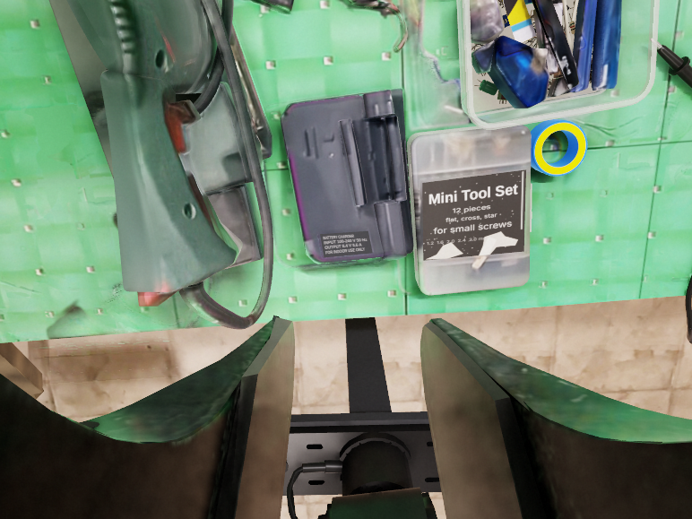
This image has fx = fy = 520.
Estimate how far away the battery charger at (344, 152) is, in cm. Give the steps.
True size: about 12.2 cm
Endpoints: (340, 95), (352, 260)
Size in pixels = sqrt((352 - 340)^2 + (260 - 95)^2) = 165 px
Distance from the camera = focal length * true size / size in pixels = 520 * 12.2 / 165 = 38.4 cm
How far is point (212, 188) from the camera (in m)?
0.35
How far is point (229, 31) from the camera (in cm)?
31.8
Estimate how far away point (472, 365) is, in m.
0.09
